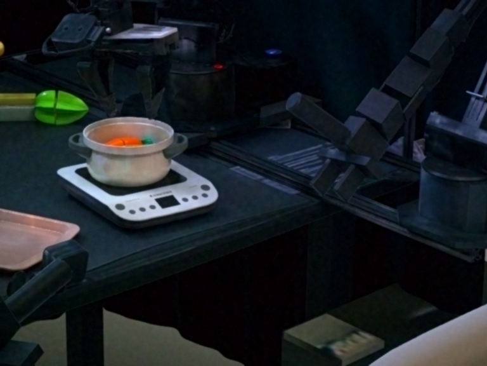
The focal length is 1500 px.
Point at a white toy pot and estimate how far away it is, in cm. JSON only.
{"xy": [145, 164], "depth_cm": 190.5}
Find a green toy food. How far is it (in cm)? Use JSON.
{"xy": [73, 112], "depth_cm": 223.2}
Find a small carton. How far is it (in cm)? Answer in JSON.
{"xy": [339, 340], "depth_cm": 207.0}
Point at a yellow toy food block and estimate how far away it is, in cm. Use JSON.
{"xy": [19, 99], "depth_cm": 224.1}
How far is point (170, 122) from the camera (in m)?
2.16
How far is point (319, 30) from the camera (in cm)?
228.6
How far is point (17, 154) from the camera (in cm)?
211.8
